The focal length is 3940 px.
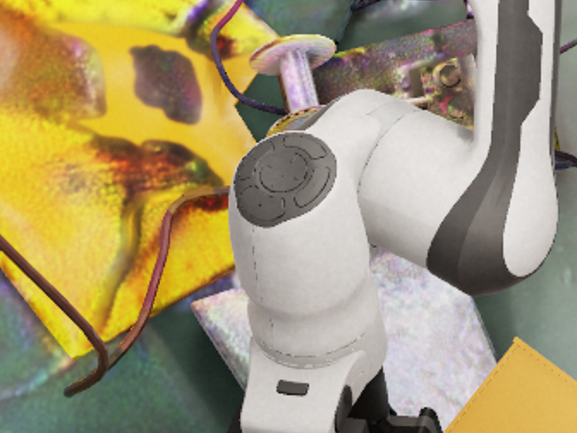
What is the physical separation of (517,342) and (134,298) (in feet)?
1.86

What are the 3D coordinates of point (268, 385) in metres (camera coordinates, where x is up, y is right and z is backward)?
(-0.112, -0.013, -2.595)

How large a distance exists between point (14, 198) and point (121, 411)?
0.19 metres

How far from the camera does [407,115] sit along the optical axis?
8.490 ft

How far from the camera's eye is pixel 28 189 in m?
2.93

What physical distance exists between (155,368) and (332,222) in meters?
0.39

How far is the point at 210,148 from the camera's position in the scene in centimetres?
291.8

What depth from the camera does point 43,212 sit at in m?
2.92

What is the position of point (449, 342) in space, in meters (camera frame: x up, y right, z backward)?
(-0.090, 0.114, -2.796)

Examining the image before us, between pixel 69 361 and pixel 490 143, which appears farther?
pixel 69 361

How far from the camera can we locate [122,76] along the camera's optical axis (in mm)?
2949

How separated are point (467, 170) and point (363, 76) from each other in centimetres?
32.6

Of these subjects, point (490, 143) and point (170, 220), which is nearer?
point (490, 143)

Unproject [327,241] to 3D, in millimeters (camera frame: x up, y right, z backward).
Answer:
(-16, 25, -2521)

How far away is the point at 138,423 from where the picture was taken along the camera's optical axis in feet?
9.38

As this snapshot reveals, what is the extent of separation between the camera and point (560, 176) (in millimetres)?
2868

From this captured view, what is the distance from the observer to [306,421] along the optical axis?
2577 millimetres

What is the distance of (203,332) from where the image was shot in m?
2.87

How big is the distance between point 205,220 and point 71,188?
0.347ft

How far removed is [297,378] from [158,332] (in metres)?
0.31
